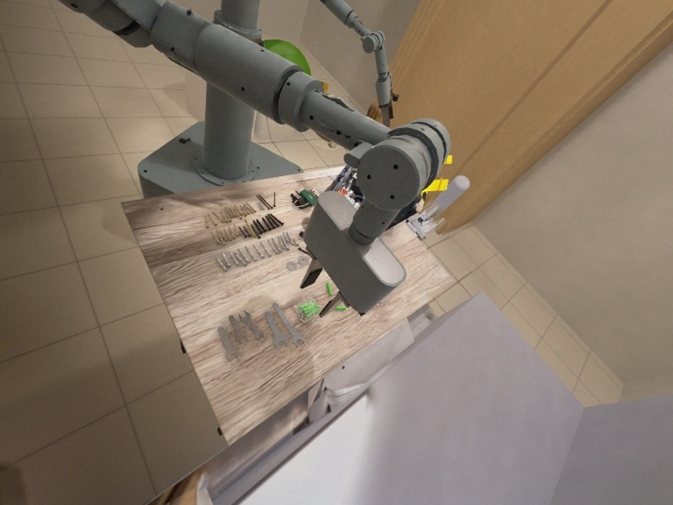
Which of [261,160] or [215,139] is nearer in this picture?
[215,139]

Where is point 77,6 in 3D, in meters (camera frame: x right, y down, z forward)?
(-0.239, -0.227, 0.260)

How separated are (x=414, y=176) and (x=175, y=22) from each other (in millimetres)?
286

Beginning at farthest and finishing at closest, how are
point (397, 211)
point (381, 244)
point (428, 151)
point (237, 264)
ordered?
point (237, 264)
point (381, 244)
point (397, 211)
point (428, 151)

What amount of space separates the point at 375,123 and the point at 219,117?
36.20 inches

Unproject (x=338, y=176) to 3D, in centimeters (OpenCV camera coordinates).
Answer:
(0.5, -17.9, 66.3)

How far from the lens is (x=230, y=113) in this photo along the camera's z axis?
95.4 centimetres

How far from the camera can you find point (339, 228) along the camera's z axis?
0.356 m

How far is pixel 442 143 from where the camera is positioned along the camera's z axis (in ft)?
0.783

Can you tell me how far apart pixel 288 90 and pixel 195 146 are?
1180 millimetres

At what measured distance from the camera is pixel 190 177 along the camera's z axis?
111.9 centimetres

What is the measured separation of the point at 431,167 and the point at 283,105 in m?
0.140

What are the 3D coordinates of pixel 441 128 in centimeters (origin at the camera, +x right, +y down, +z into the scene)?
(9.2, -10.9, 24.7)

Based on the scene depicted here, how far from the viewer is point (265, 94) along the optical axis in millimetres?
249

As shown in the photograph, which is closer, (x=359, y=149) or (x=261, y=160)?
(x=359, y=149)

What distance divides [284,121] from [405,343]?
1.514 ft

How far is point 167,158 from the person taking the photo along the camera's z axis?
1.131 meters

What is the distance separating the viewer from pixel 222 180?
115.9cm

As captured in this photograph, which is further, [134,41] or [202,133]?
[202,133]

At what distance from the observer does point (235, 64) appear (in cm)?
25.2

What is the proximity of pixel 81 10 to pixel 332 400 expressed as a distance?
1.754 ft

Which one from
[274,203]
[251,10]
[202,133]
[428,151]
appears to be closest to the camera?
[428,151]

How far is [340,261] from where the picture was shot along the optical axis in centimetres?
37.7
